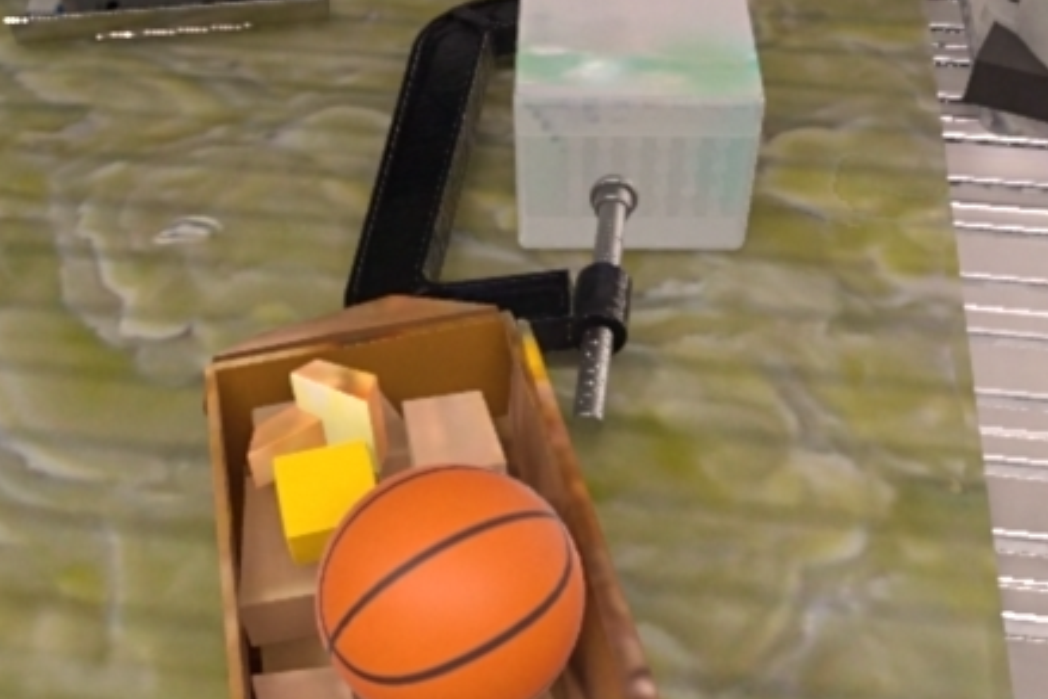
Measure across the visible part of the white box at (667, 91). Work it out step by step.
Physical span ≈ 10.8 cm
Edges: (515, 91), (761, 91)
Apparent span = 761 - 515 = 246 px
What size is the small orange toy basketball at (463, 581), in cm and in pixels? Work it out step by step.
Physical span ≈ 5.9 cm
Edges: (354, 691), (545, 501)
Apparent span = √((545 - 354)² + (691 - 501)²) = 269 px
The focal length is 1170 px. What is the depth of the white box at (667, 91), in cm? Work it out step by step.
Depth = focal length × physical span / apparent span = 1170 × 10.8 / 246 = 51.4 cm
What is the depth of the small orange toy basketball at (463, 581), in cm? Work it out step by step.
Depth = focal length × physical span / apparent span = 1170 × 5.9 / 269 = 25.7 cm
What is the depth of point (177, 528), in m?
0.467
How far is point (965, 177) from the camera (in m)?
0.621
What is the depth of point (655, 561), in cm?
45.6
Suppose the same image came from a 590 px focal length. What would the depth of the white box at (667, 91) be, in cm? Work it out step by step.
Depth = focal length × physical span / apparent span = 590 × 10.8 / 246 = 25.9 cm
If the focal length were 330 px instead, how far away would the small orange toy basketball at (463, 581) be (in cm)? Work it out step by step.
Depth = focal length × physical span / apparent span = 330 × 5.9 / 269 = 7.2 cm
